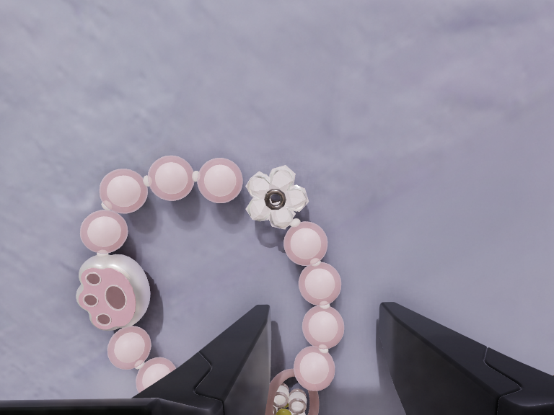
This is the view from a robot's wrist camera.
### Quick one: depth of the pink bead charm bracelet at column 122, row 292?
The camera is 10.4 cm from the pink bead charm bracelet at column 122, row 292.

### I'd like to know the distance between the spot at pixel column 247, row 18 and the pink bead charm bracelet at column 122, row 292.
Around 8.4 cm, point to point.

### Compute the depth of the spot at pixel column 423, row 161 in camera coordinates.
Roughly 10.6 cm from the viewpoint.

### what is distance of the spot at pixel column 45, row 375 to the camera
12.4 cm.

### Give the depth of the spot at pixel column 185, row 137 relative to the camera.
It's 10.6 cm away.

